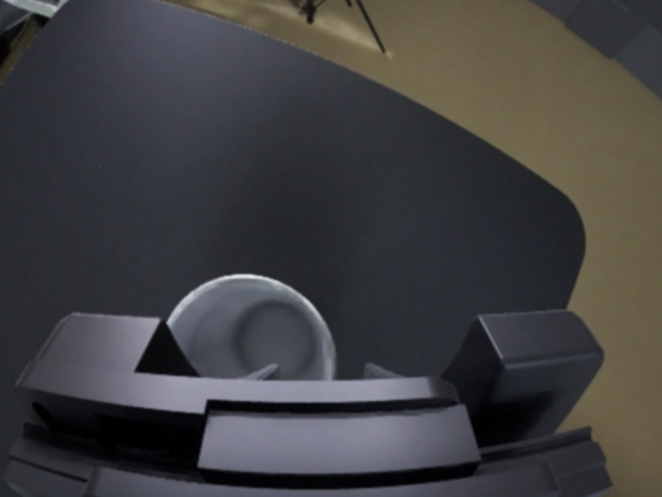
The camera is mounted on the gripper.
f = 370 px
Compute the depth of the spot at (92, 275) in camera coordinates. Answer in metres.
Its depth is about 0.285 metres.
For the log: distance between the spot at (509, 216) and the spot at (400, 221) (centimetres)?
It comes to 10.1 centimetres.
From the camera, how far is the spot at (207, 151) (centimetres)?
I'd estimate 30.4 centimetres.
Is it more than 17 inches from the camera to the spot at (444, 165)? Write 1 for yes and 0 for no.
0
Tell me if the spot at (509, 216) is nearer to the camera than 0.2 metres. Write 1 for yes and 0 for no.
0
